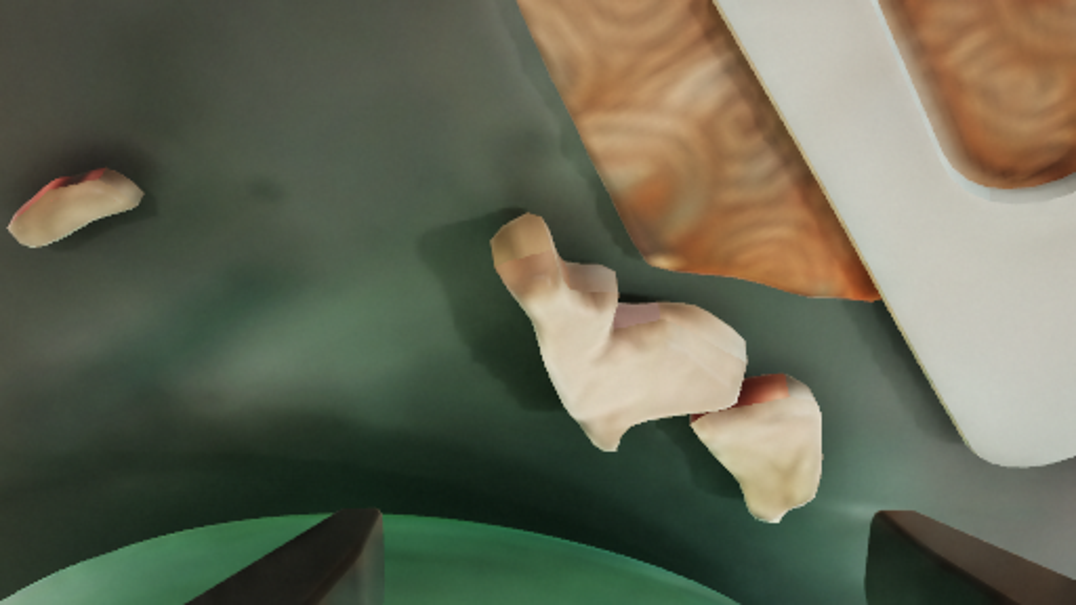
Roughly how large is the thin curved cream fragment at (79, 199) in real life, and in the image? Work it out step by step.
Actual span ≈ 2.1 cm
Edges: (8, 230), (128, 178)
Apparent span = √((128 − 8)² + (230 − 178)²) = 131 px
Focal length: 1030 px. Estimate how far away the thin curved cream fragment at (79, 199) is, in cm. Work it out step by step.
Distance = focal length × actual span / apparent span = 1030 × 2.1 / 131 = 16.5 cm
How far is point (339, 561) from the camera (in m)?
0.090
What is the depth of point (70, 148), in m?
0.157
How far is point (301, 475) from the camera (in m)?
0.211
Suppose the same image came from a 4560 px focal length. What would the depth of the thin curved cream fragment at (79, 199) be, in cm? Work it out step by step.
Distance = focal length × actual span / apparent span = 4560 × 2.1 / 131 = 73.1 cm
